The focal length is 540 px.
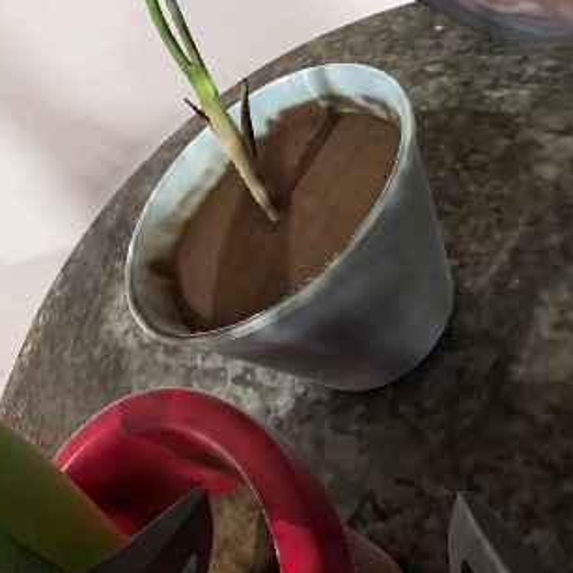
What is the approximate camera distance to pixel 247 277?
0.739 ft

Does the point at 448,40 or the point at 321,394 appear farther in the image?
the point at 448,40

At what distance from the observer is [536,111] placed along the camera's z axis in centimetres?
29.7

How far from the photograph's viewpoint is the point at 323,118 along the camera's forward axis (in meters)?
0.257

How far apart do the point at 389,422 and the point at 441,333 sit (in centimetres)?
5.0

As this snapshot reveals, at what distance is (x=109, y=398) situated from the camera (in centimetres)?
39.5

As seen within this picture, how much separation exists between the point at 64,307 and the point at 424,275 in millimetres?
420

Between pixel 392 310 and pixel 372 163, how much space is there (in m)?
0.062

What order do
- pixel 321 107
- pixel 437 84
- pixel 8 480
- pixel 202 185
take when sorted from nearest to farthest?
pixel 8 480 → pixel 321 107 → pixel 202 185 → pixel 437 84

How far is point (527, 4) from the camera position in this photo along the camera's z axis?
1.038 feet

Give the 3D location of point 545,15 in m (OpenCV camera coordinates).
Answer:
(0.170, -0.192, 0.312)

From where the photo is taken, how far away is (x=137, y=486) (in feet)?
0.621

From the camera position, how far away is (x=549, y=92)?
0.980 ft

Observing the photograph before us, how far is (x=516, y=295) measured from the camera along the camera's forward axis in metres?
0.244

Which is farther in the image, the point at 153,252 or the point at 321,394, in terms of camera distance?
the point at 321,394

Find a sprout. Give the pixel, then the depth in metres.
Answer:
(221, 127), 0.204 metres

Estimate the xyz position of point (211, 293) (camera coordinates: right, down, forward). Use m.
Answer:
(-0.032, 0.003, 0.234)

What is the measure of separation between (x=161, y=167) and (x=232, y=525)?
432mm
